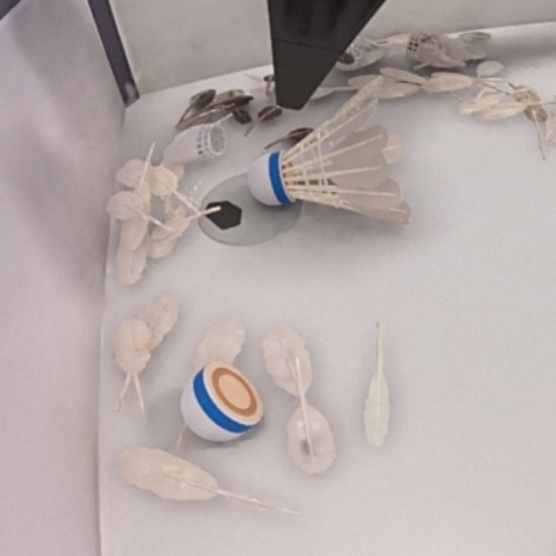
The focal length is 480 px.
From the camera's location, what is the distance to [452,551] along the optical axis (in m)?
0.133

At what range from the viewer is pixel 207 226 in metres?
0.240

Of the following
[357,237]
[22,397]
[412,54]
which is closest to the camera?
[22,397]

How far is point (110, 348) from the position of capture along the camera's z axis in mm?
200

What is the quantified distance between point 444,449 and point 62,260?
16.3 cm

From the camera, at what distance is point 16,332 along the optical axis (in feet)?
0.439

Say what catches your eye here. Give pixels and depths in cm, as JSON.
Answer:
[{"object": "blue band cork", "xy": [210, 406], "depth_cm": 15.0}, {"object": "plastic skirt", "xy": [428, 49], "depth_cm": 30.3}, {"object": "shuttlecock", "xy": [370, 148], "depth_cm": 19.1}, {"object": "feather", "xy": [378, 406], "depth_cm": 16.6}]

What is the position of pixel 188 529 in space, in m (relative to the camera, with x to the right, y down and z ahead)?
(-0.030, 0.088, 0.148)

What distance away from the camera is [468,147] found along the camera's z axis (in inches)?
10.07

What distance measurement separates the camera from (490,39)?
340 millimetres

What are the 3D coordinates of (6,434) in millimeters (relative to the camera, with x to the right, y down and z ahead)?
(-75, 47, 114)

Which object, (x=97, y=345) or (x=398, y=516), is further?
(x=97, y=345)

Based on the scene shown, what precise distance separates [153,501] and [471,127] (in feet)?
0.861

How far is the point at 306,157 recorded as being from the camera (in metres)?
0.269

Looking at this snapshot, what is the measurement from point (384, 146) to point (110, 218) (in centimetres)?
15.6

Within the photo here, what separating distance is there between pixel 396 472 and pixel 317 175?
0.131 m

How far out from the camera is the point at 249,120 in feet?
0.973

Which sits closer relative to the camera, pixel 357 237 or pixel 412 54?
pixel 357 237
